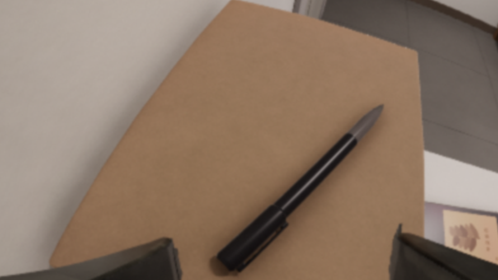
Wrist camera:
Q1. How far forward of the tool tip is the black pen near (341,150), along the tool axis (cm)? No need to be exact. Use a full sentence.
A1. The fingertips would draw even with the black pen near (341,150) after a forward move of 11 cm.

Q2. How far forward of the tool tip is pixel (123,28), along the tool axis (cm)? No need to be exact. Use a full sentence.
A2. The fingertips would draw even with pixel (123,28) after a forward move of 10 cm.

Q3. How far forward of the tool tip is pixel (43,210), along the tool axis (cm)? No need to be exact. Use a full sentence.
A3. The fingertips would draw even with pixel (43,210) after a forward move of 5 cm.

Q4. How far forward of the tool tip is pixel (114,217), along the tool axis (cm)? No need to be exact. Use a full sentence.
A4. The fingertips would draw even with pixel (114,217) after a forward move of 6 cm.

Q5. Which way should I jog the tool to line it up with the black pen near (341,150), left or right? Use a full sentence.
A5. Compared with the jaws, the black pen near (341,150) is off to the right.

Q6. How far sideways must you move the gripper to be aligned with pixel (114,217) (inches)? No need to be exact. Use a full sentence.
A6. Measured sideways from the fingers, the position of pixel (114,217) is 3 in to the left.

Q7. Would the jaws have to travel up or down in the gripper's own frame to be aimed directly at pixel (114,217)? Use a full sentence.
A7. For pointing at pixel (114,217), the required vertical shift in the tool frame is down.

